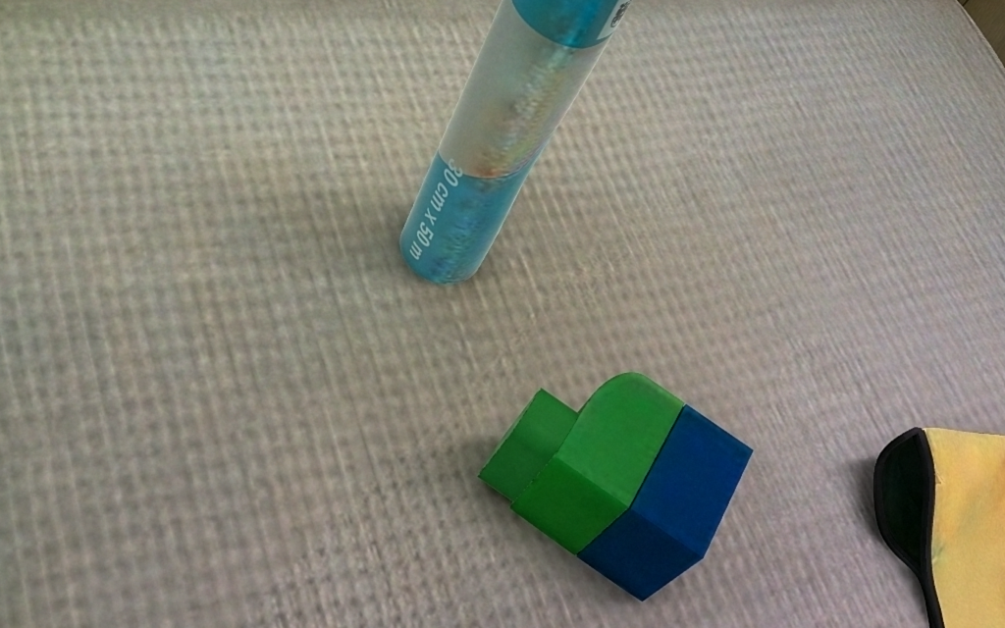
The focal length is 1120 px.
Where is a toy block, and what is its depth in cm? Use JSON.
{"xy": [690, 459], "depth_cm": 49.9}
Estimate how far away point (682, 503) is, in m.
0.485
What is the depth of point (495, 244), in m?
0.605
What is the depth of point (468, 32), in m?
0.685
